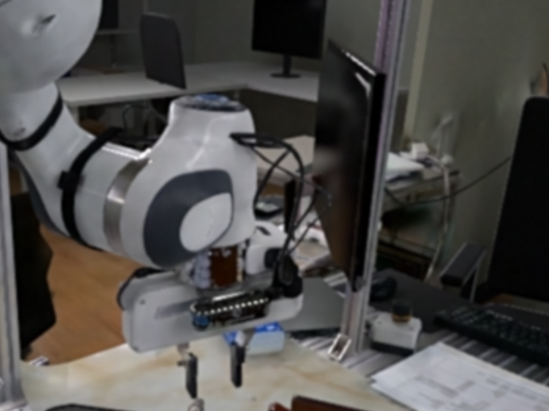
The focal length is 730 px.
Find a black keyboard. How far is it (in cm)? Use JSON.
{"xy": [490, 331], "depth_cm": 137.0}
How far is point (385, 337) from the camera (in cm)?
132.7
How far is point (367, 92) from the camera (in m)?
1.05
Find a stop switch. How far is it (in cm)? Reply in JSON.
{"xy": [386, 339], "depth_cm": 132.6}
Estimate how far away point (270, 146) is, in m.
0.68
